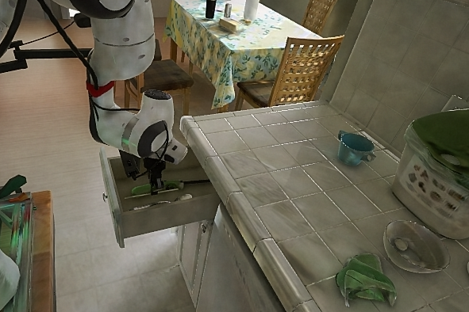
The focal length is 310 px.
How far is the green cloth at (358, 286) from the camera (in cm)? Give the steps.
Real size: about 8.9 cm
Edges: (342, 294), (384, 275)
Apparent size = sqrt((384 - 342)^2 + (294 - 275)^2) = 46 px
Distance from the camera = focal length * real size / apparent size = 310 * 8.9 / 46 = 60.0 cm
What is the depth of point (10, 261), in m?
0.587
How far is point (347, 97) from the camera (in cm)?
117.4
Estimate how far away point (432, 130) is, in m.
0.747
